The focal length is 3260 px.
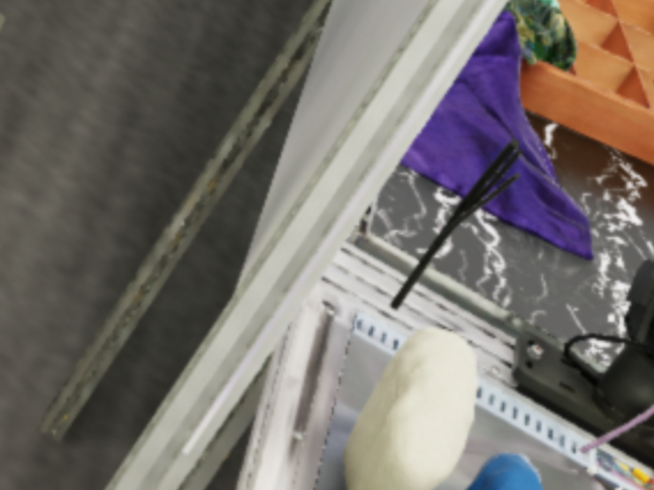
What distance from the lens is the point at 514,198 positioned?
283.5 centimetres

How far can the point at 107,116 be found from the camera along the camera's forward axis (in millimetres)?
4253

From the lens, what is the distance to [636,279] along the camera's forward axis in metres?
2.59

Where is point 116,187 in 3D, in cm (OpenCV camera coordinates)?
(-26.6, -7.3, 412.0)

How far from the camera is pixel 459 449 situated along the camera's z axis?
7.400 ft

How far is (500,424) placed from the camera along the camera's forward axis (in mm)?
2536

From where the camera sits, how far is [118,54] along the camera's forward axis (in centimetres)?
440.5

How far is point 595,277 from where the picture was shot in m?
2.83

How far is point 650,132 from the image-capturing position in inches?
120.36

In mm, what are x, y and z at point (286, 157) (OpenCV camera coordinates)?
(-34, -74, 2764)

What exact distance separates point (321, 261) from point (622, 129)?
823 mm

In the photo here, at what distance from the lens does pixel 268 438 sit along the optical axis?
92.17 inches

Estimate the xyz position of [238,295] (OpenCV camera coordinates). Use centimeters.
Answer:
(-6.4, 3.6, 233.9)
